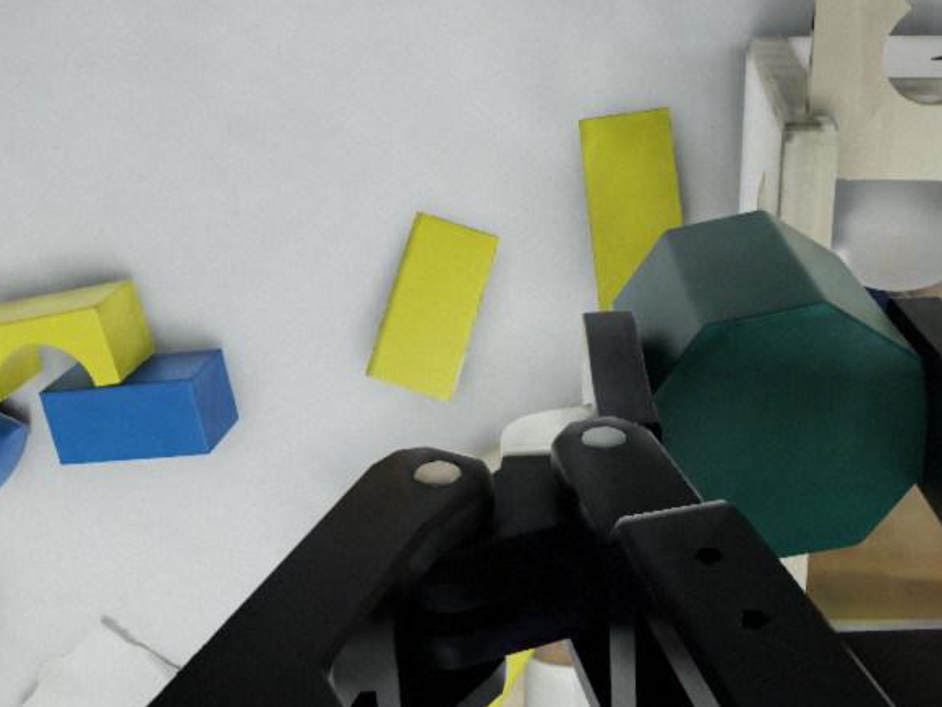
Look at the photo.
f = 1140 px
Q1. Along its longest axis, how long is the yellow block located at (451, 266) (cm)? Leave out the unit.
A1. 6.0

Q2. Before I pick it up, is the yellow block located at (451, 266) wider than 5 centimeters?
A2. No

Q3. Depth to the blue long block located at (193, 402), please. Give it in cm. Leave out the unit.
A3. 40.4

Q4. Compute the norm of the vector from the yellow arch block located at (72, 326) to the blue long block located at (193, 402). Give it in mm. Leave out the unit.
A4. 50

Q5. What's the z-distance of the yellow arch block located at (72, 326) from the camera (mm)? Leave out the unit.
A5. 402

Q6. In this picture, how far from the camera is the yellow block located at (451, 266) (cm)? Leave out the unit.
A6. 39.6

